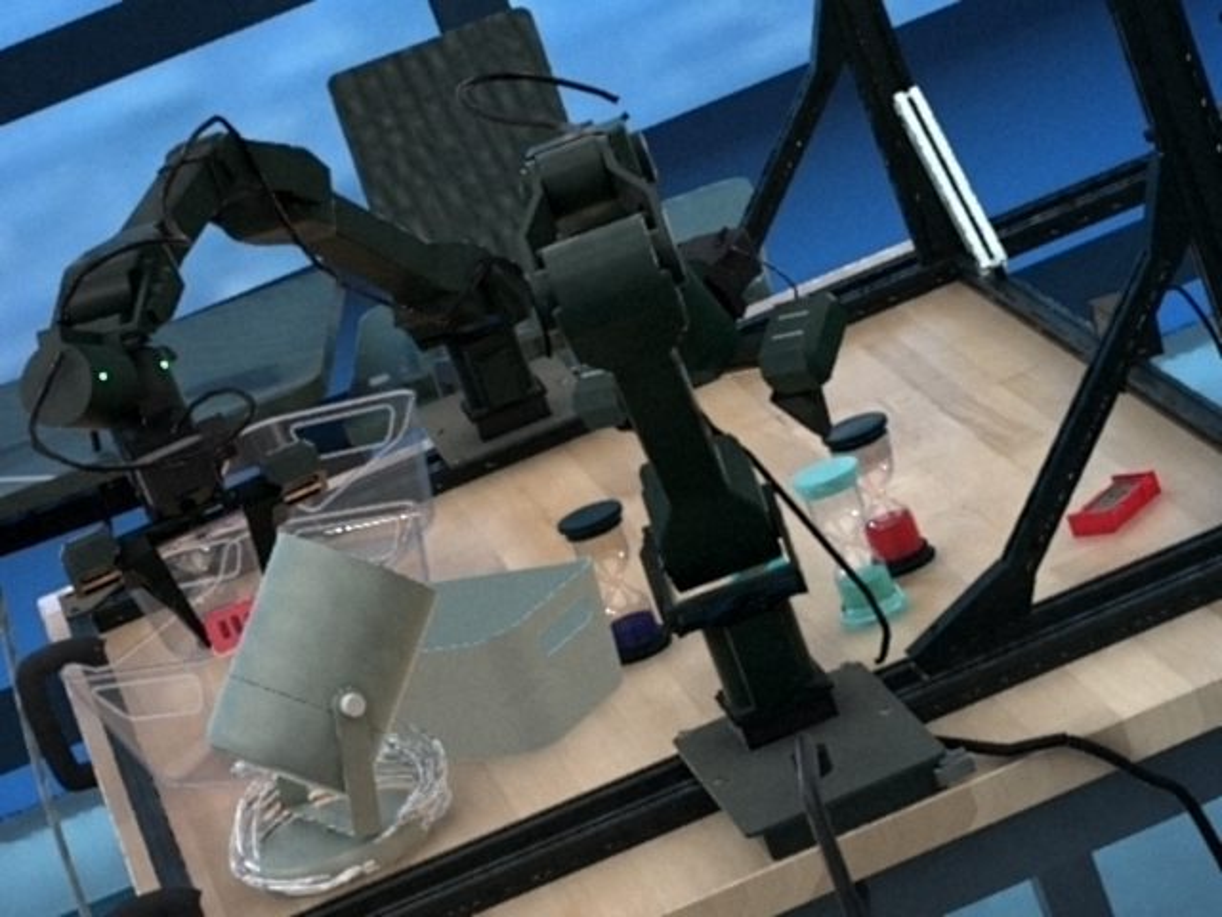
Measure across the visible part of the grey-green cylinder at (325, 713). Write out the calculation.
Actual size ~ 21.5 cm
Opposite edges: (314, 542), (337, 890)
Size in pixels = sqrt((337 - 314)**2 + (890 - 542)**2) = 349 px
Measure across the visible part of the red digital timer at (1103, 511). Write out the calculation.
Actual size ~ 7.2 cm
Opposite edges: (1074, 538), (1153, 469)
Size in pixels = sqrt((1153 - 1074)**2 + (538 - 469)**2) = 105 px
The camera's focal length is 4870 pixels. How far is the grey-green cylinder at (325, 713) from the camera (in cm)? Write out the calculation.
Distance from the camera = focal length * actual size / size in pixels = 4870 * 21.5 / 349 = 300.0 cm
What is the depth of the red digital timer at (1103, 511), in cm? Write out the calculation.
Distance from the camera = focal length * actual size / size in pixels = 4870 * 7.2 / 105 = 333.9 cm
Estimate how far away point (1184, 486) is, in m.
3.164
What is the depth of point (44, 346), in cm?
323.9
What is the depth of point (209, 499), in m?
3.320
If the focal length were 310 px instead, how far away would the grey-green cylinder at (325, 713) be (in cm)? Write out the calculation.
Distance from the camera = focal length * actual size / size in pixels = 310 * 21.5 / 349 = 19.1 cm
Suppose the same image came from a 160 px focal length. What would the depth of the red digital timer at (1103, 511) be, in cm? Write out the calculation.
Distance from the camera = focal length * actual size / size in pixels = 160 * 7.2 / 105 = 11.0 cm
